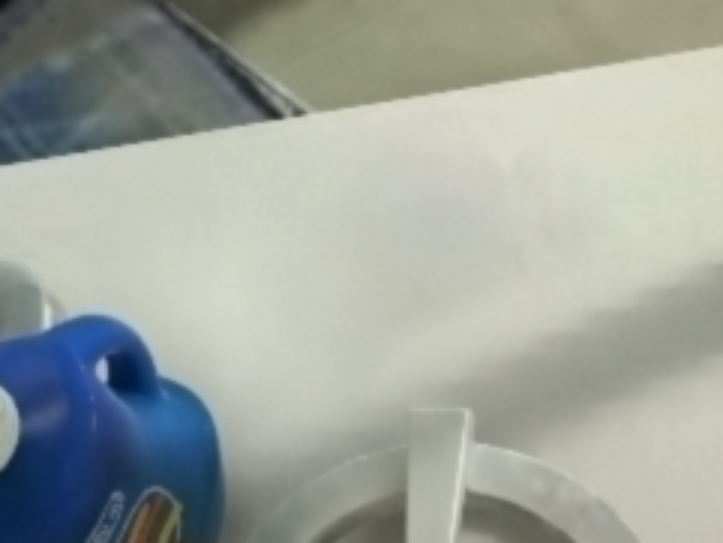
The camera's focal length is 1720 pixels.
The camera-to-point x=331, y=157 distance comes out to 0.51 m.
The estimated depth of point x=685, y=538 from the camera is 0.44 m.
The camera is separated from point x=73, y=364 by 0.40 m.
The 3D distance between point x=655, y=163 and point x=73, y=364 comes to 0.18 m.
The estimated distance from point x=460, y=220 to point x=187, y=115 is 0.95 m.
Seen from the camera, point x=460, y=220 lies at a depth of 0.50 m.
